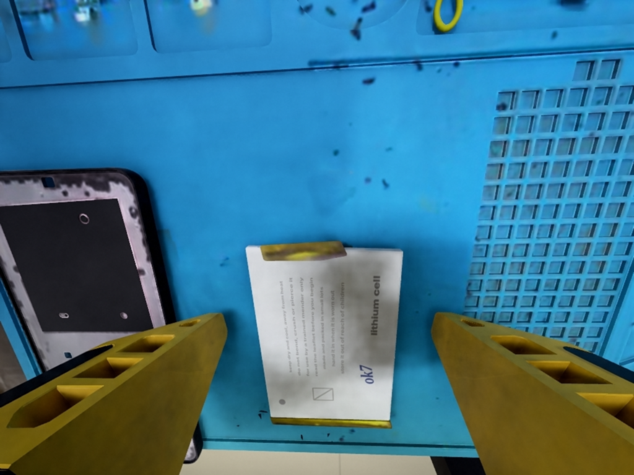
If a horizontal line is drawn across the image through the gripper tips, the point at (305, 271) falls above it.
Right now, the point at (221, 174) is 0.079m from the gripper tips.
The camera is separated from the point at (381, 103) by 0.078m.
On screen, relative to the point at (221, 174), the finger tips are lower.
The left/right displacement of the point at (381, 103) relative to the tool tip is 0.019m right.
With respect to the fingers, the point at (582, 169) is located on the right.
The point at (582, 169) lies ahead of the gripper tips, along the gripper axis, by 0.019m.
